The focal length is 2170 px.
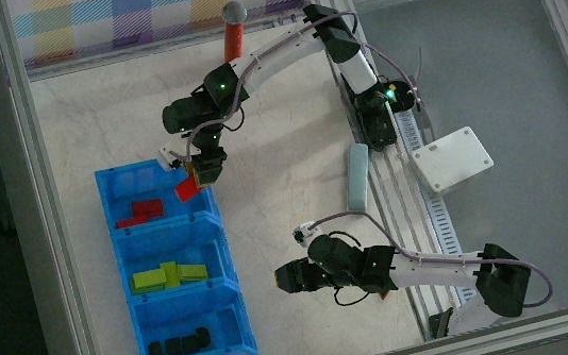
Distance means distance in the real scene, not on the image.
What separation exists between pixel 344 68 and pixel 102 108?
0.568 meters

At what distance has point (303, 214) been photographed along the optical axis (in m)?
4.551

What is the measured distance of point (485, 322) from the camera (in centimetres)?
417.7

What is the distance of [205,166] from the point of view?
437.2cm

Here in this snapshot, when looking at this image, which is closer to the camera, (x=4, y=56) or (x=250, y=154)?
(x=4, y=56)

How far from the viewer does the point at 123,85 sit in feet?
15.356

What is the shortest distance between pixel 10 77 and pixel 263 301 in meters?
1.034

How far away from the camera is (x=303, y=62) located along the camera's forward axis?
4.727 m

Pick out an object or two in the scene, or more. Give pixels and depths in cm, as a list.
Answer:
- blue container (163, 242): 444.6 cm
- red toy microphone (233, 39): 459.7 cm
- pale blue pencil case (354, 162): 458.6 cm
- red toy brick (183, 192): 440.2 cm
- blue bin (202, 305): 439.2 cm
- white box (462, 156): 459.6 cm

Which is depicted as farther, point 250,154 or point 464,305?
point 250,154

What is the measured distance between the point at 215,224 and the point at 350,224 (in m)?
0.299

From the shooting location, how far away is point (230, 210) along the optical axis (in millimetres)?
4548

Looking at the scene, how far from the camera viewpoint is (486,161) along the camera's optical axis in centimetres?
459.2

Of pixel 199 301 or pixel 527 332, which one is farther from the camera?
pixel 199 301

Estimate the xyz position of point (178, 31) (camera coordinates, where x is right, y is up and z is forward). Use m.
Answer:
(-0.234, 0.324, 4.808)

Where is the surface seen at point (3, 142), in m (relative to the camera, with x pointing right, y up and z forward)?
(-0.533, 0.066, 4.132)

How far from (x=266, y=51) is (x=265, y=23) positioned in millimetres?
606

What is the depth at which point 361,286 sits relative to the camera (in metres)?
4.137
